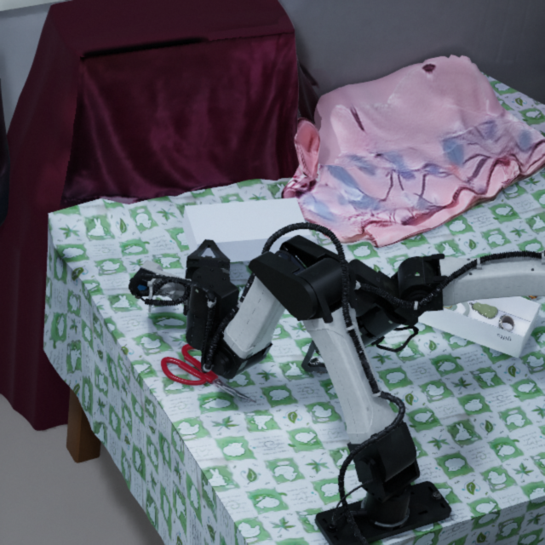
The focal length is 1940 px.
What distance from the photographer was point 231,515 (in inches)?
111.01

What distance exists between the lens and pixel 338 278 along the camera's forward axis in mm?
2720

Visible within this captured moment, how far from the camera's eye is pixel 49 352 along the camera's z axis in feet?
11.14

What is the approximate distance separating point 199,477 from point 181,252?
0.50 metres

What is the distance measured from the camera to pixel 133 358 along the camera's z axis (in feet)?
10.02

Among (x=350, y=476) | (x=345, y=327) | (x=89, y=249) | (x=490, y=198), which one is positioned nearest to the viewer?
(x=345, y=327)

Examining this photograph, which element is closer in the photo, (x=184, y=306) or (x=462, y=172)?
(x=184, y=306)

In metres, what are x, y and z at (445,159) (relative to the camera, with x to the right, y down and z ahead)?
(0.314, -0.205, 3.526)

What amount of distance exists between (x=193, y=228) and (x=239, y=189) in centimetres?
31.3

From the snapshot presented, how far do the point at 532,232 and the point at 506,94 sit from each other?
1.324 feet

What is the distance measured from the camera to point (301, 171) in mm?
3437

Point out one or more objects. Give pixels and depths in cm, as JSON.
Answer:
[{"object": "olive jade pendant", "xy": [482, 307], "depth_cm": 322.5}, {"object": "pink cloth", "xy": [398, 179], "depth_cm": 346.2}, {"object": "red handled scissors", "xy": [213, 379], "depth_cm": 302.6}]

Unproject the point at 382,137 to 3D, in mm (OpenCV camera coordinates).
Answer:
(202, -247, 3564)

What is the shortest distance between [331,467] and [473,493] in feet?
0.71

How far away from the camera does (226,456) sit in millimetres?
2911

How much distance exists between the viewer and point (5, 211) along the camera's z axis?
339.2 centimetres

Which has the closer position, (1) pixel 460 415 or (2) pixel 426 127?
(1) pixel 460 415

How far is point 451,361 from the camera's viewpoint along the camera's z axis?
3.14 metres
